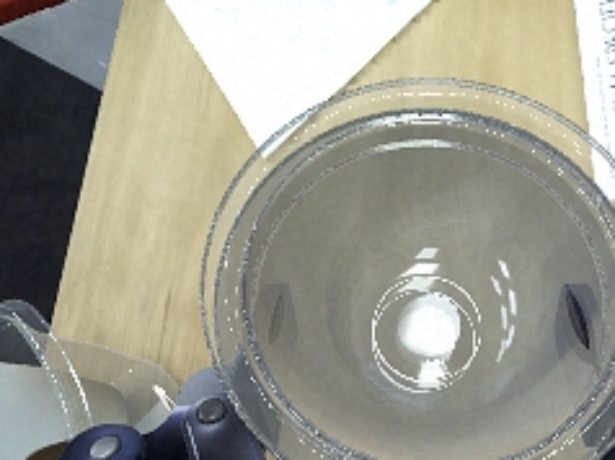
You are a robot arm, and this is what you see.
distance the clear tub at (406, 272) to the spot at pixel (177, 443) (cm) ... 7.9
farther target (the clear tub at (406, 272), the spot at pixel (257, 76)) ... spot at pixel (257, 76)
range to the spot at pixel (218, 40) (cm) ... 47.1
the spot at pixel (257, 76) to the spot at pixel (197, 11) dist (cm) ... 11.2
